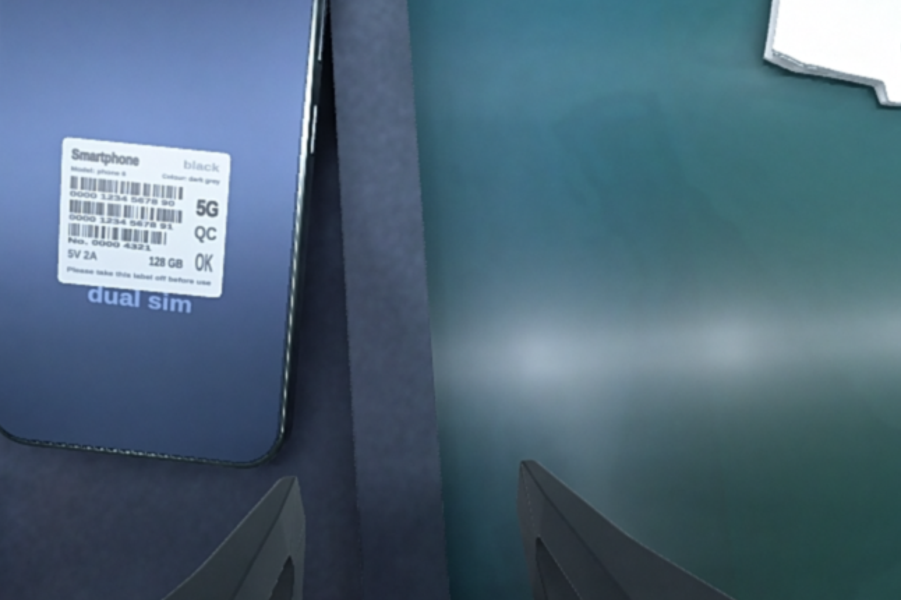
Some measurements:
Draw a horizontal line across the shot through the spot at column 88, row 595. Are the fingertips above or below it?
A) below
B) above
B
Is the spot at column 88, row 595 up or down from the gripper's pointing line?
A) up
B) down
B
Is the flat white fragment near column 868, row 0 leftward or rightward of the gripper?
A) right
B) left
A
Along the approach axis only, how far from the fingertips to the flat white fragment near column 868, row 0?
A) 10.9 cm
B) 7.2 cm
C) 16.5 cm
A
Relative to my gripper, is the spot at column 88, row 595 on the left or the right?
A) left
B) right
A
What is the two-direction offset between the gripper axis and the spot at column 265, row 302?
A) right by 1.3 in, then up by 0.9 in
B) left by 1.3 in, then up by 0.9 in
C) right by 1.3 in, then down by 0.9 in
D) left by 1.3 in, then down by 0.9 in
B
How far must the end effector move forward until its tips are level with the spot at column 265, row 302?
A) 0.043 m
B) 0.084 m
A
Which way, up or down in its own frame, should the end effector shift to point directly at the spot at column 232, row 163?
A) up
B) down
A
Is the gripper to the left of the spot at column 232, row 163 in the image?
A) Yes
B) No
B
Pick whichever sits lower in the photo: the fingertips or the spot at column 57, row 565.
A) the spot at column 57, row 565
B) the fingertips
A
